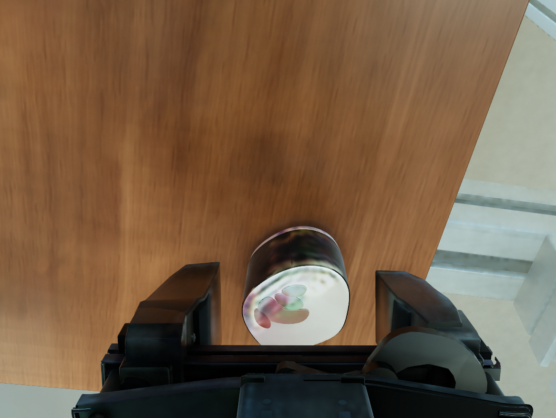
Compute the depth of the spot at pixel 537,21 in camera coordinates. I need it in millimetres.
687 millimetres.

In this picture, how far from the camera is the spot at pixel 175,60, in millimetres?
181 millimetres.

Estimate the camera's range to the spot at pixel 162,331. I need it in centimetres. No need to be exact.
15 centimetres.

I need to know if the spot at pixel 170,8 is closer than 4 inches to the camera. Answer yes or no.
No.

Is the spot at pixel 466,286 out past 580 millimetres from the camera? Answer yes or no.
No.

